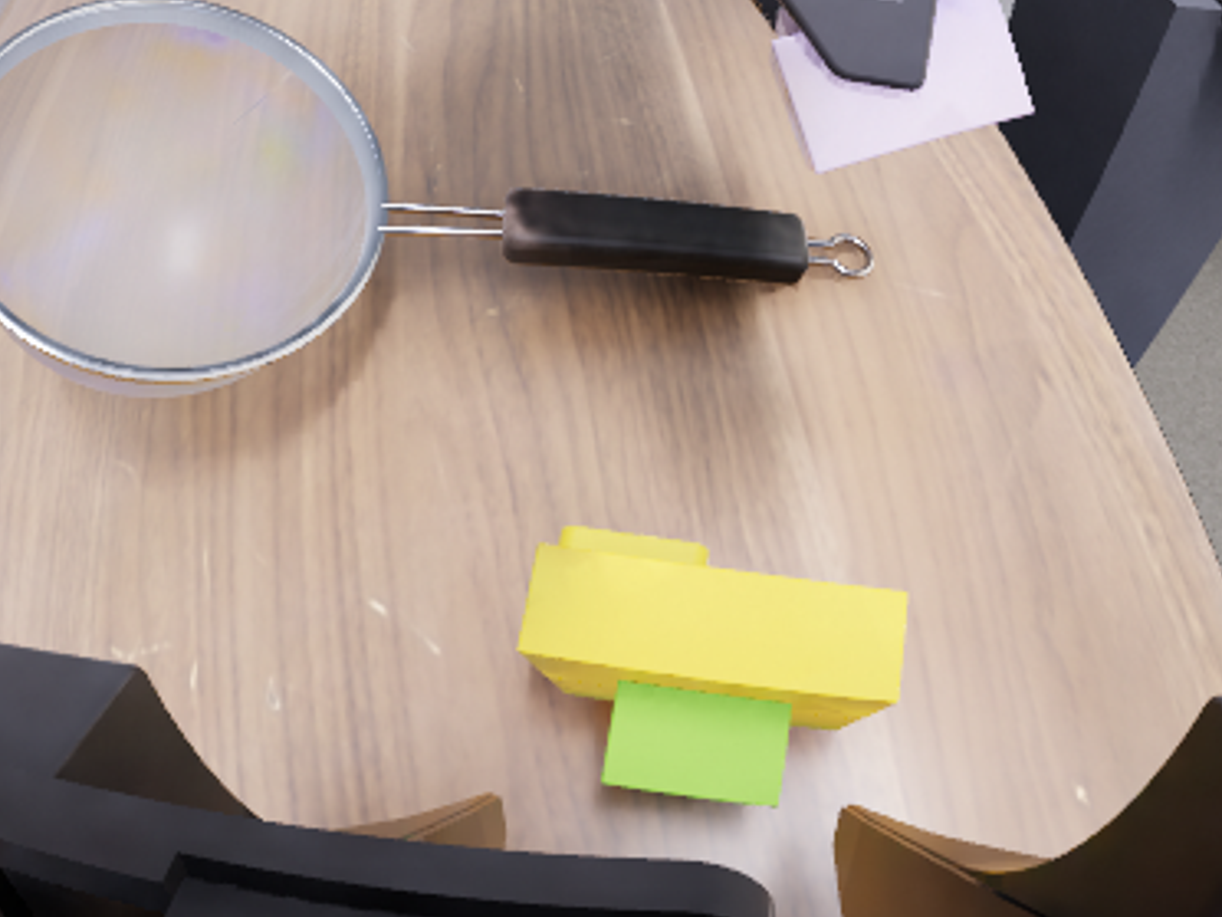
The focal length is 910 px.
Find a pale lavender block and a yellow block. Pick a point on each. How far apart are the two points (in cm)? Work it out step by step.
Pale lavender block: at (855, 126), depth ≈ 11.3 cm
Yellow block: at (783, 658), depth ≈ 14.5 cm
Offset in the image plane ≈ 7.7 cm
Depth offset = 14.5 - 11.3 = 3.2 cm
Distance = sqrt(offset in the image plane^2 + depth offset^2) = sqrt(7.7^2 + 3.2^2) = 8.3 cm
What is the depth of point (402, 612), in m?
0.216
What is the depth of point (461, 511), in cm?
23.0
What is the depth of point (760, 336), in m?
0.257
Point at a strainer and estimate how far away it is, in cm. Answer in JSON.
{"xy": [126, 165], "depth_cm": 25.0}
